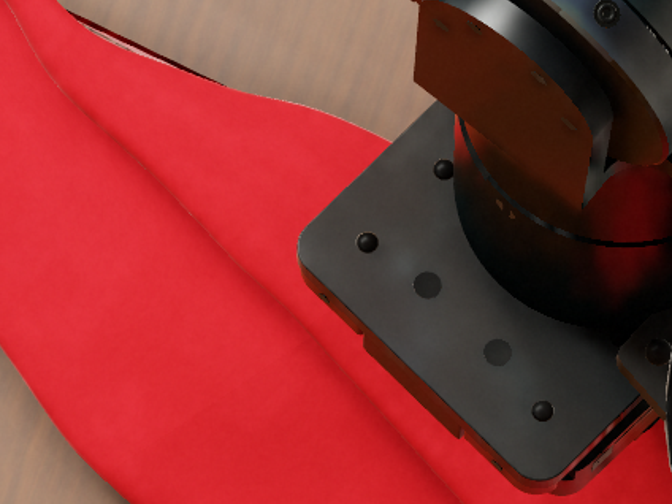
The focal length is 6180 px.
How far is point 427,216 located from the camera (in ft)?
3.705

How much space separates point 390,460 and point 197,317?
0.162 feet

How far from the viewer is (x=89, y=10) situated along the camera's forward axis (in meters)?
1.291

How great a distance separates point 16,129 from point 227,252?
0.183 feet

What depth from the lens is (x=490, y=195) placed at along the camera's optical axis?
1.081 metres

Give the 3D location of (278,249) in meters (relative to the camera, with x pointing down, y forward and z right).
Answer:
(0.000, 1.241, -0.012)

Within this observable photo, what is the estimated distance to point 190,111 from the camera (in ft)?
4.122

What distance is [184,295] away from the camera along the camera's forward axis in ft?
4.106

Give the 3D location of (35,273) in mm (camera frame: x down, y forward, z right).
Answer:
(4, 1261, -61)

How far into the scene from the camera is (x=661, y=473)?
1223 millimetres

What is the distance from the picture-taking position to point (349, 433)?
1240 mm

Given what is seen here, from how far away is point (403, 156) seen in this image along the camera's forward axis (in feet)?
3.715

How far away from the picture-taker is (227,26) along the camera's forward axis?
128.9cm

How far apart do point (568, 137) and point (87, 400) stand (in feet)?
0.947

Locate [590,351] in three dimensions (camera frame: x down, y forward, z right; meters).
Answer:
(0.018, 1.123, 0.046)
